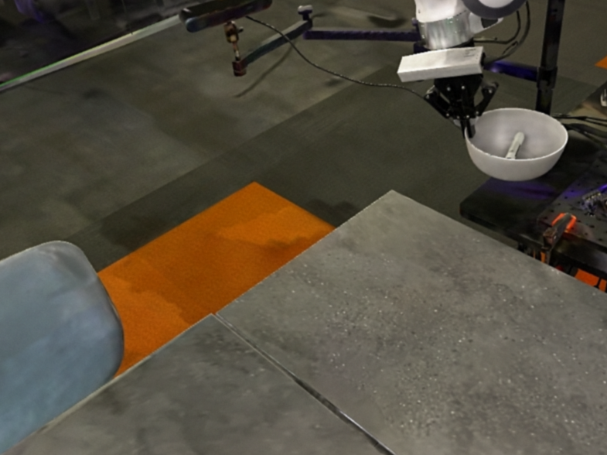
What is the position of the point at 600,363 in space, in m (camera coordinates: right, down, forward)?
(0.358, 0.164, 0.779)

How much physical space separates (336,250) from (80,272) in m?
0.523

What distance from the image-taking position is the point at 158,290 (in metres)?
2.438

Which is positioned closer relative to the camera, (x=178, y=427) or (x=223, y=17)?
(x=178, y=427)

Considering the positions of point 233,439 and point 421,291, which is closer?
point 233,439

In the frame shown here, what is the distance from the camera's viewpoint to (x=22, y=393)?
47.37 inches

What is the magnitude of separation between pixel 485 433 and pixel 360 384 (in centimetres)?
15.7

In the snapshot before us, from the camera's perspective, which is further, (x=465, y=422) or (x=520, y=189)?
(x=520, y=189)

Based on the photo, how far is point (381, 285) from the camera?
928 mm

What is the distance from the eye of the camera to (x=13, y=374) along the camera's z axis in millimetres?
1190

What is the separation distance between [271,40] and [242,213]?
1449mm

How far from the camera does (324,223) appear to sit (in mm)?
2642

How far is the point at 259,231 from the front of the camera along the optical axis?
2.646 m

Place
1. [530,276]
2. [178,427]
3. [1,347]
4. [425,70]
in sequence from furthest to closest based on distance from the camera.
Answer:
[1,347] > [425,70] > [530,276] > [178,427]

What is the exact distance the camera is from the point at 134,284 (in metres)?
2.481

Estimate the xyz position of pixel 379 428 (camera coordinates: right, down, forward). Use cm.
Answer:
(8.7, 22.9, 74.5)

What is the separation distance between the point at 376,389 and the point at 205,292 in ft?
5.488

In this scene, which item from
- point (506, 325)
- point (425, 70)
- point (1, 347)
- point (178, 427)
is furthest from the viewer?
point (1, 347)

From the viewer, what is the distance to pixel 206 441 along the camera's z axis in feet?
2.490

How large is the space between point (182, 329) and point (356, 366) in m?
1.538

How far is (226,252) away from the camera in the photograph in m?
2.566

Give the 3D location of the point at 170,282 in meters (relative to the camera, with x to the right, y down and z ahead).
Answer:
(-0.497, 0.204, 2.468)

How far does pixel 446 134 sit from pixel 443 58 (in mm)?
2114
